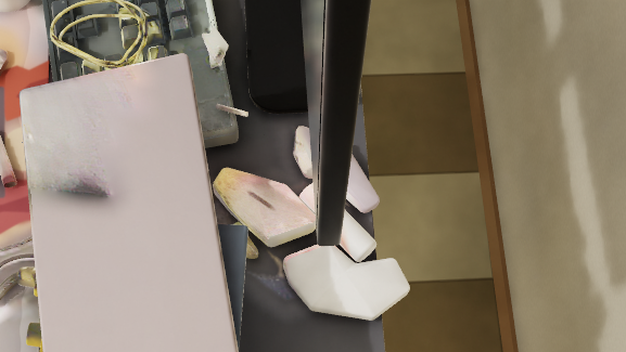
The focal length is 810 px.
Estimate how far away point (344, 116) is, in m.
0.393
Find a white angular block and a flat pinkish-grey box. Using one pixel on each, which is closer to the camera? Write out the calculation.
White angular block: pixel (359, 291), depth ≈ 66.9 cm
Flat pinkish-grey box: pixel (135, 323), depth ≈ 56.2 cm
Comparison: 56.2 < 66.9
Answer: flat pinkish-grey box
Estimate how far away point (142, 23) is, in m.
0.710
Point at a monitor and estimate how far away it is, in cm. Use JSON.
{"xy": [323, 69], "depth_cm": 35.9}
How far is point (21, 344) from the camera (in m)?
0.663
